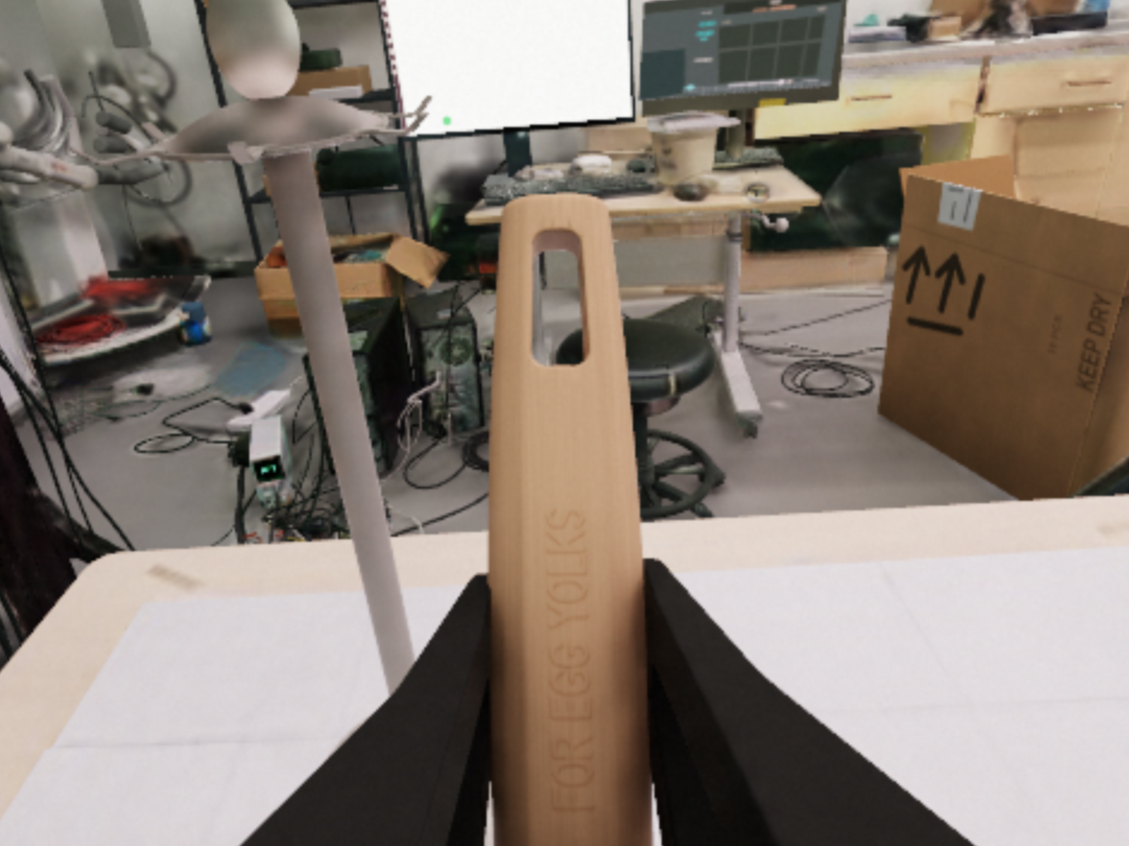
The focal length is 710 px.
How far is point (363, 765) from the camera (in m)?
0.06
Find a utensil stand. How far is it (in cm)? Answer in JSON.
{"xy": [255, 32], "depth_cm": 23.5}
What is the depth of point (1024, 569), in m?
0.54
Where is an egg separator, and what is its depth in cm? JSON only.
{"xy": [538, 677], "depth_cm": 9.7}
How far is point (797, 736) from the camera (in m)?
0.06
